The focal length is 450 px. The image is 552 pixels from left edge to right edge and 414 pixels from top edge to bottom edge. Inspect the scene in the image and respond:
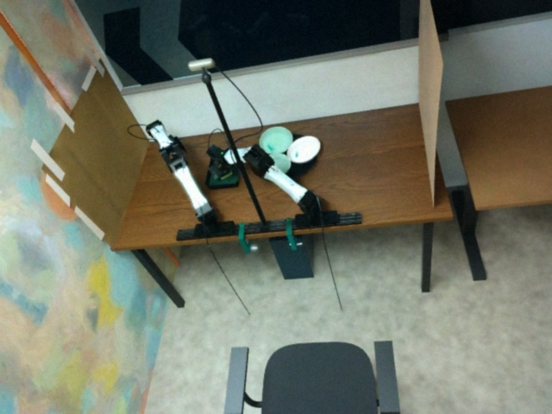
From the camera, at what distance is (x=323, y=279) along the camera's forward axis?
278.9 centimetres

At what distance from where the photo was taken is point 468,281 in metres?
2.571

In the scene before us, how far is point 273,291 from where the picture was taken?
9.234 ft

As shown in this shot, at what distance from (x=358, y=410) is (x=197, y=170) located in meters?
1.484

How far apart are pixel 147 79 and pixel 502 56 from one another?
6.111ft

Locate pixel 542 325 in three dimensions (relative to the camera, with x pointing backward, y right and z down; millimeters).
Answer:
(-2330, 1368, 608)

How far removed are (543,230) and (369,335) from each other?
1.208 metres

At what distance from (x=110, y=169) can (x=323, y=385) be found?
4.923ft

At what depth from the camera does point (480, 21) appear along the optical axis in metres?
2.173

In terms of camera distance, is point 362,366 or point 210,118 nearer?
point 362,366

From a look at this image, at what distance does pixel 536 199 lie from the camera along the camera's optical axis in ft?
6.401

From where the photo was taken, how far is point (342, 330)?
2555 mm

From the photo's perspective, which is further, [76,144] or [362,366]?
[76,144]

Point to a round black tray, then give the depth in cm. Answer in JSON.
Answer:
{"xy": [295, 174], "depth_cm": 236.9}

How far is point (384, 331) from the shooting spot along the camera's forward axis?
249.8 cm

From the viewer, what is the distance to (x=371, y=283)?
8.864 feet

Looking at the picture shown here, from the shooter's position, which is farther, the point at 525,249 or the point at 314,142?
the point at 525,249

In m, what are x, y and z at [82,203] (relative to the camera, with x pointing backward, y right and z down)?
(-2.124, -0.904, -0.018)
